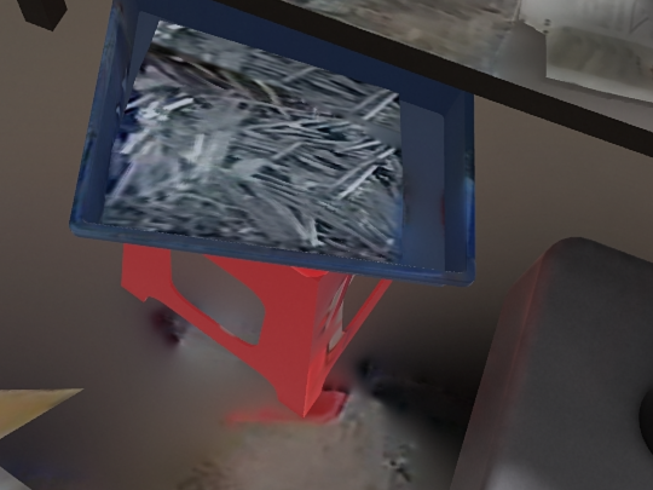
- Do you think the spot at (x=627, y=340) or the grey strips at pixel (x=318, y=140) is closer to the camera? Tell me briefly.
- The grey strips at pixel (x=318, y=140).
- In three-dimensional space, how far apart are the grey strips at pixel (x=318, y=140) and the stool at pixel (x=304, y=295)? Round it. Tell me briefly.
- Just about 18 centimeters.
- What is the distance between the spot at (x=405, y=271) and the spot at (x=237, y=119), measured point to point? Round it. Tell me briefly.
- Just about 27 centimeters.
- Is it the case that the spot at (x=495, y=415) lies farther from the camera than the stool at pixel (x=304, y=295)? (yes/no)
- Yes
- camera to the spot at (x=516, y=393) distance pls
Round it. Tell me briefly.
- Approximately 102 centimeters.
